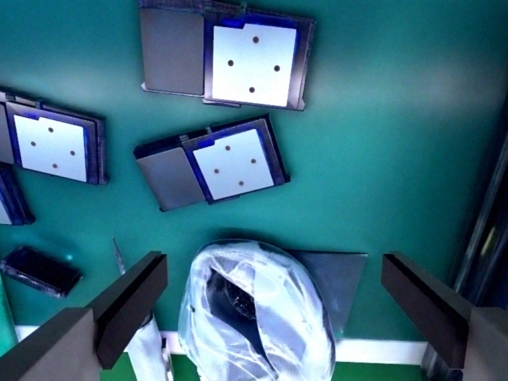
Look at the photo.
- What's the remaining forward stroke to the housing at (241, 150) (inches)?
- ~5.2 in
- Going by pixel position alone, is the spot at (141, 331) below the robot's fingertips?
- yes
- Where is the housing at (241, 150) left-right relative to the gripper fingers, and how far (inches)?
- left 0.9 in
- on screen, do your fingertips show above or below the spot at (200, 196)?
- below
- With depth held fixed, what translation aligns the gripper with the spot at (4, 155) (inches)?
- left 8.9 in; up 1.4 in
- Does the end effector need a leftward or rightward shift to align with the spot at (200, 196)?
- left
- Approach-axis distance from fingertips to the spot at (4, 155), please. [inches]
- ~5.8 in
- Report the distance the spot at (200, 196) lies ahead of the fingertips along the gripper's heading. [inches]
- ~5.8 in
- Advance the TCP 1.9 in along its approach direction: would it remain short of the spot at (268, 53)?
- yes
